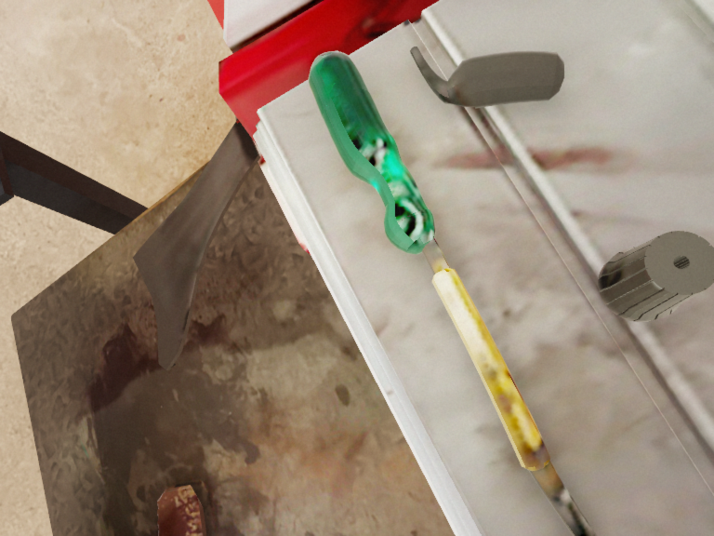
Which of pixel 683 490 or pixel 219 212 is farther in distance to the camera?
pixel 219 212

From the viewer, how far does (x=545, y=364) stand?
0.219 metres

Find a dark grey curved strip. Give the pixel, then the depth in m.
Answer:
(179, 250), 0.325 m

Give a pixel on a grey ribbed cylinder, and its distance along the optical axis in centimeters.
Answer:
(664, 281), 16.9 centimeters

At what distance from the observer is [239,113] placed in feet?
1.092

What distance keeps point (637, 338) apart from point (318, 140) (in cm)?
19.8

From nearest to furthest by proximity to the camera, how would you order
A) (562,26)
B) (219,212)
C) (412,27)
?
(562,26), (412,27), (219,212)

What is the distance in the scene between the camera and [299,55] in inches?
13.00

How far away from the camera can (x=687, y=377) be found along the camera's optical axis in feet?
0.672

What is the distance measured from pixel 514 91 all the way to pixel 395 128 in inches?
2.62

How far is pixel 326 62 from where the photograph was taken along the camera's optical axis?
0.801ft

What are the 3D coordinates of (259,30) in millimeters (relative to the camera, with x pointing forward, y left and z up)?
(340, 72, 176)

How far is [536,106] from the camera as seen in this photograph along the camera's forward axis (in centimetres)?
24.8

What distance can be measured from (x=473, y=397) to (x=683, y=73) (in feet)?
0.646

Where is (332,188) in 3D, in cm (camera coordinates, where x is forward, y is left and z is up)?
(26.5, 1.4, 4.6)

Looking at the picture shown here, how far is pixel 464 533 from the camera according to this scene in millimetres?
226

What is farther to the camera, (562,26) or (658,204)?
(562,26)

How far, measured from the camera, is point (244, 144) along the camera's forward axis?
332 mm

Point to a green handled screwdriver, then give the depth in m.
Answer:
[365, 136], 0.231 m

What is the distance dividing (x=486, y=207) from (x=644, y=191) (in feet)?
0.248
